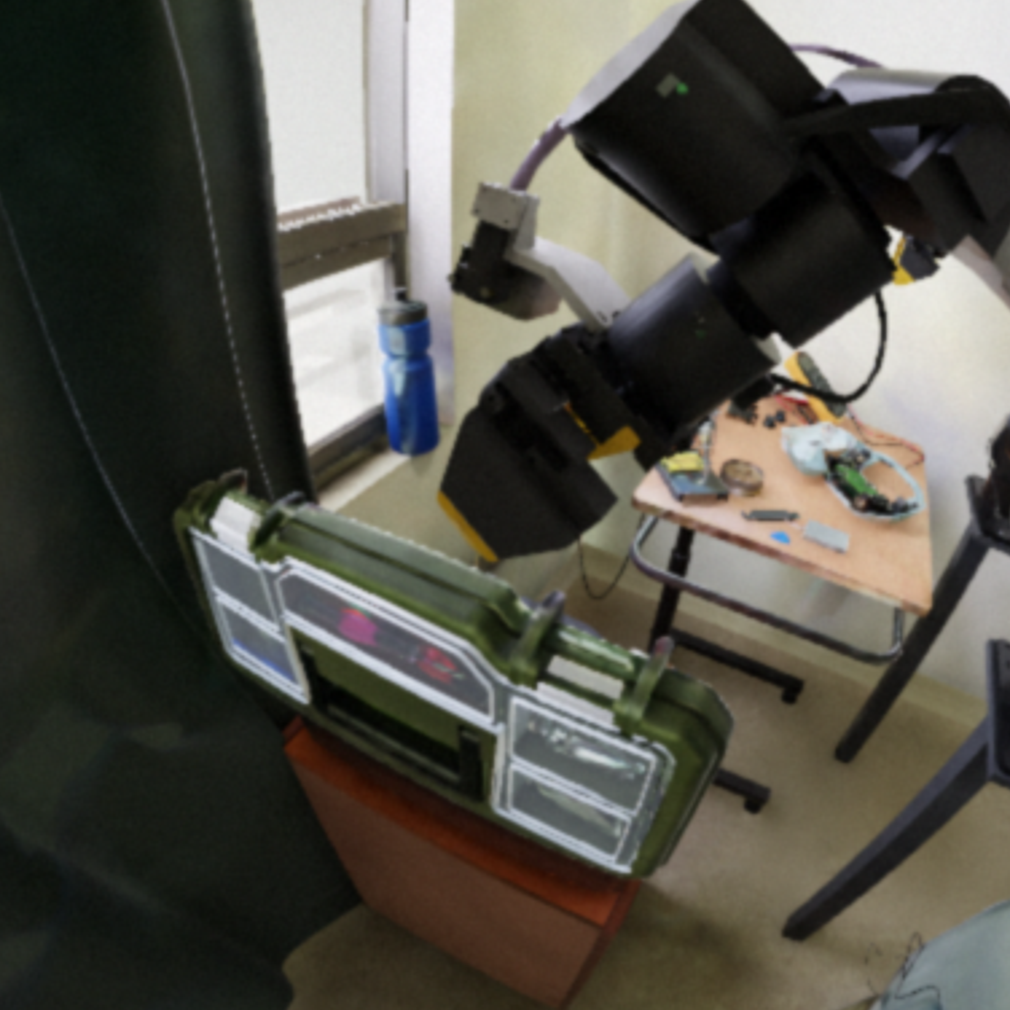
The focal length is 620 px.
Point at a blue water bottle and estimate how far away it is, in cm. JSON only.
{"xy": [409, 350], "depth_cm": 74.5}
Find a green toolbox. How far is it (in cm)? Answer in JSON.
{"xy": [557, 713], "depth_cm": 31.1}
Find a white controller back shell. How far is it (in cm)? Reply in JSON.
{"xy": [812, 436], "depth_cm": 92.8}
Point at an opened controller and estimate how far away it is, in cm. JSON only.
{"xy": [858, 500], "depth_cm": 76.6}
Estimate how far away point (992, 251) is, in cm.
16.6
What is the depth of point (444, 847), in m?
0.565
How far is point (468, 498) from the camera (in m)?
0.231
